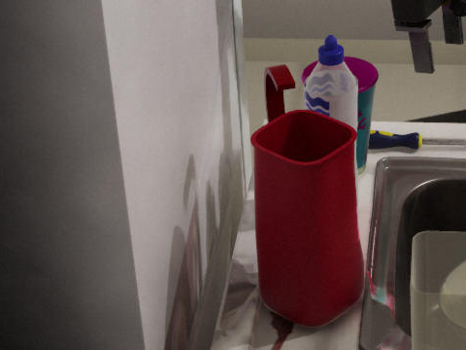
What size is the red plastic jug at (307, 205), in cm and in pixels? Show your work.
Physical span: about 23.6 cm
Endpoints: (302, 110), (314, 327)
Span in pixels = sqrt((314 - 302)^2 + (327 - 110)^2) = 217 px
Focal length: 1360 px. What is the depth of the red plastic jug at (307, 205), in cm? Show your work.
Depth = focal length * physical span / span in pixels = 1360 * 23.6 / 217 = 147.9 cm
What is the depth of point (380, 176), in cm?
173.6
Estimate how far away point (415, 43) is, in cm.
165.4
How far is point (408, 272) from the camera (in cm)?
174.8
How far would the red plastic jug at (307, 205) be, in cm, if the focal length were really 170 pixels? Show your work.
Depth = focal length * physical span / span in pixels = 170 * 23.6 / 217 = 18.5 cm
